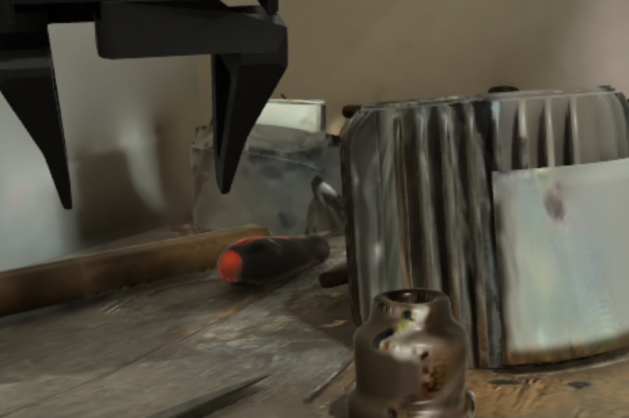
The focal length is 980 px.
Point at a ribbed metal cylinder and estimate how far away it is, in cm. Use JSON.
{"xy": [478, 194], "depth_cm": 43.5}
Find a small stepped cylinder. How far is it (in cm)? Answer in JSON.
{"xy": [394, 384], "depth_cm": 34.4}
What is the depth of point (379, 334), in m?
0.350
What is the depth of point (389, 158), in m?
0.461
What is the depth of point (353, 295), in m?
0.486
